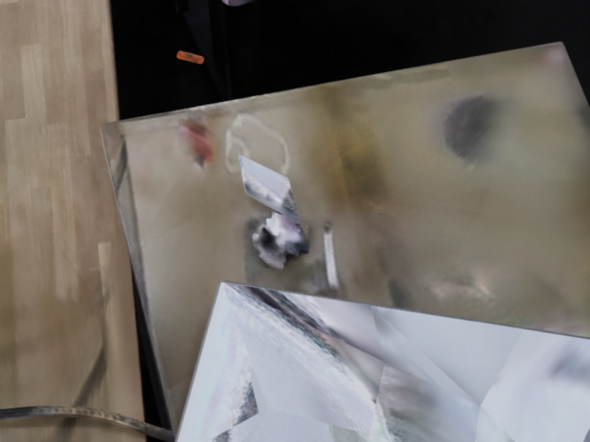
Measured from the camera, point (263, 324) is 7 feet away.
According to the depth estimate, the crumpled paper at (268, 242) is 8 feet from the camera.
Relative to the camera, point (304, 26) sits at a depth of 12 feet.
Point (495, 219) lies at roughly 8 feet from the camera.
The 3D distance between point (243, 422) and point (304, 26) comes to 5 feet.
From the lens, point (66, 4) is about 9 feet away.
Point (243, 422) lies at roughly 7 feet from the camera.
